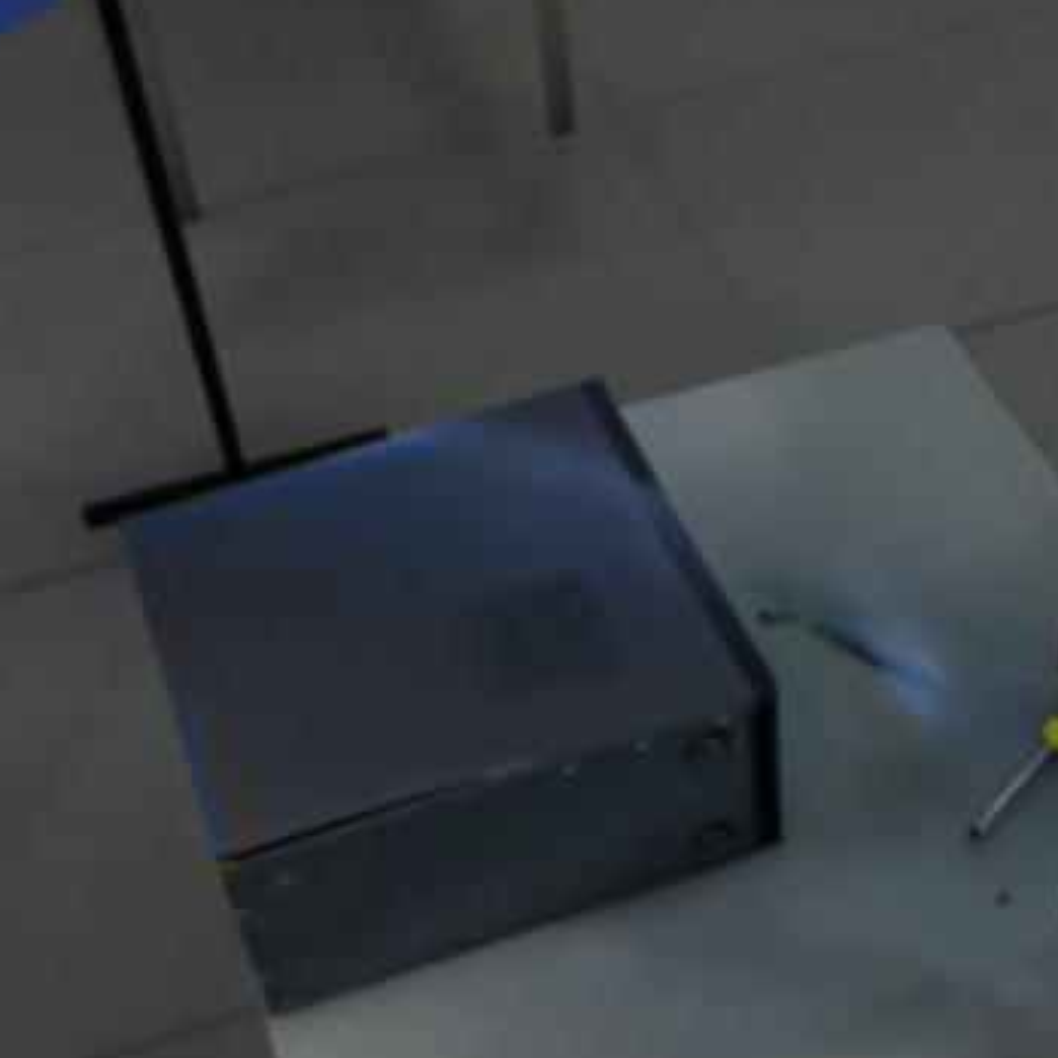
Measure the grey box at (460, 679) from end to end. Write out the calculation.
Real span ≈ 36.8 cm
Edges: (192, 769), (722, 592)
Span in the image = √((722 - 192)² + (769 - 592)²) = 559 px
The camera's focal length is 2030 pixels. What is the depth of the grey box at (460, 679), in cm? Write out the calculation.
Distance = focal length × real span / span in the image = 2030 × 36.8 / 559 = 133.6 cm
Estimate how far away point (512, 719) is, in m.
1.306
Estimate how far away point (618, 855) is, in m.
1.364
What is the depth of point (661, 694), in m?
1.312
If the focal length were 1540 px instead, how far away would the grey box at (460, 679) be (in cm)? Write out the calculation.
Distance = focal length × real span / span in the image = 1540 × 36.8 / 559 = 101.4 cm
